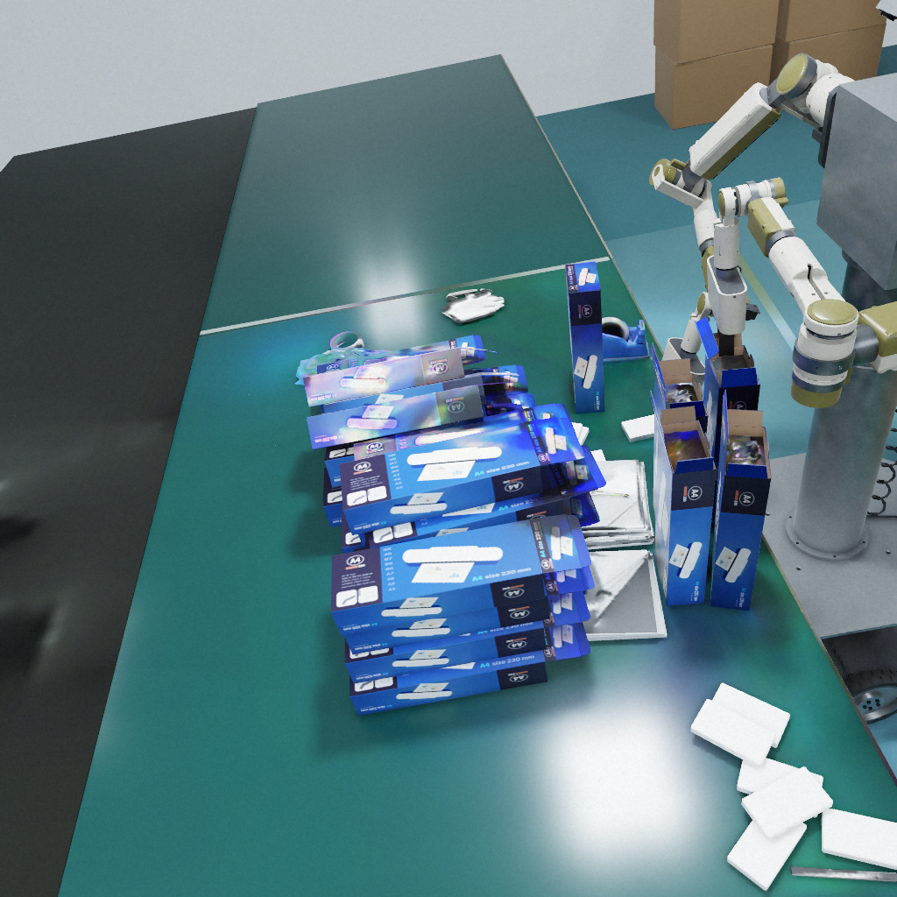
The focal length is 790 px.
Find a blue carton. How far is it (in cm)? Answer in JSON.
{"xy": [745, 480], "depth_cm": 129.2}
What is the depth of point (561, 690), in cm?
145.1
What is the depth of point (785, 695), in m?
1.376
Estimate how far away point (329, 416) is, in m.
1.627
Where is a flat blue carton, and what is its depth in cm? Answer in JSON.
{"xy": [419, 485], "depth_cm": 141.8}
